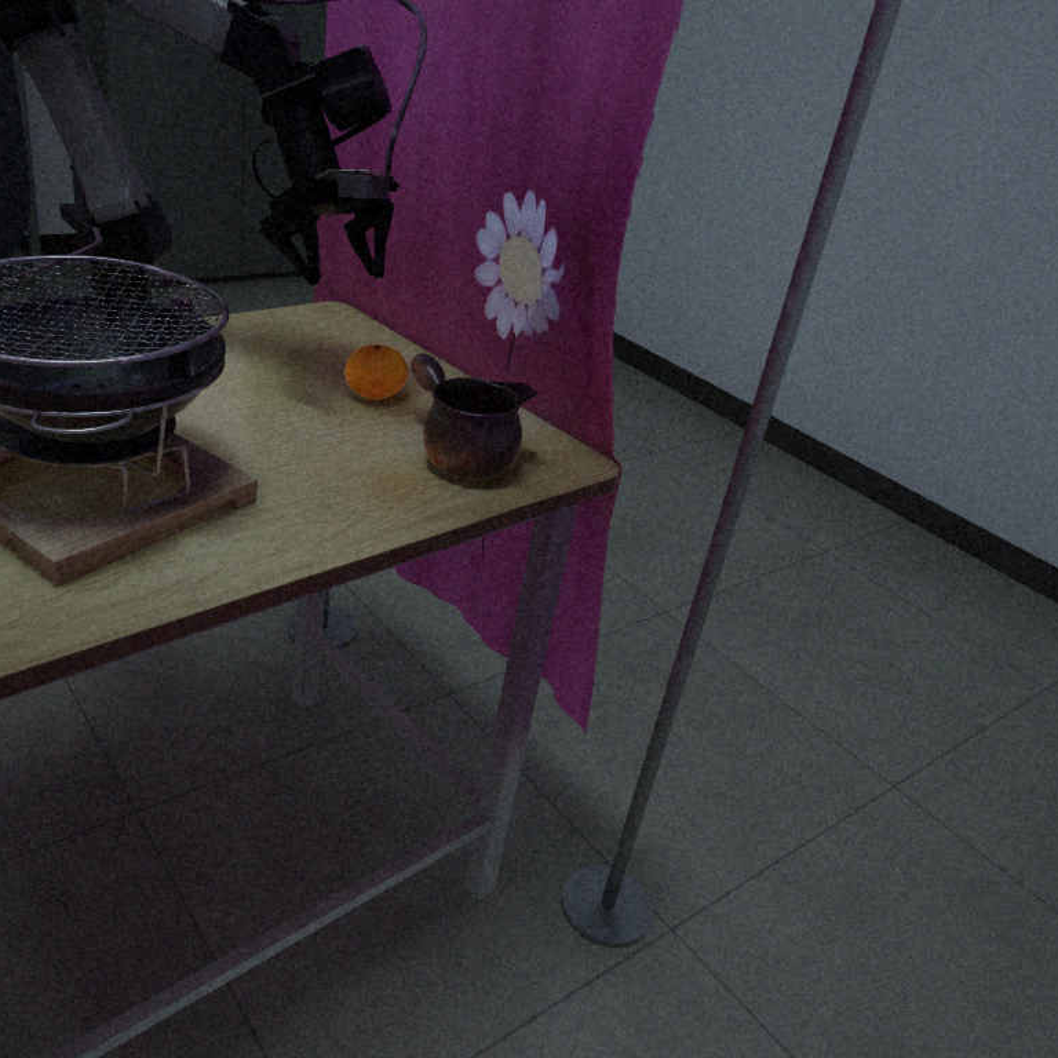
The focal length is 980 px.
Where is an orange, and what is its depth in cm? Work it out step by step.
Location: (379, 376)
Opposite edges: (344, 371), (407, 371)
Apparent size = 407 - 344 = 63 px
Actual size ≈ 7.5 cm
Depth = focal length · actual size / apparent size = 980 · 7.5 / 63 = 116.7 cm
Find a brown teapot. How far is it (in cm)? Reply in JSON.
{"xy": [464, 430], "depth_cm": 101.5}
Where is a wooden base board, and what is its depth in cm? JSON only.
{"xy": [51, 546], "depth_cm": 81.2}
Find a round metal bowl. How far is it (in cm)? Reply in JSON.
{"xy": [110, 396], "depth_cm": 78.3}
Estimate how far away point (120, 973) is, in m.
1.313
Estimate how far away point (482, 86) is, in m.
1.161
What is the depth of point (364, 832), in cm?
157.0
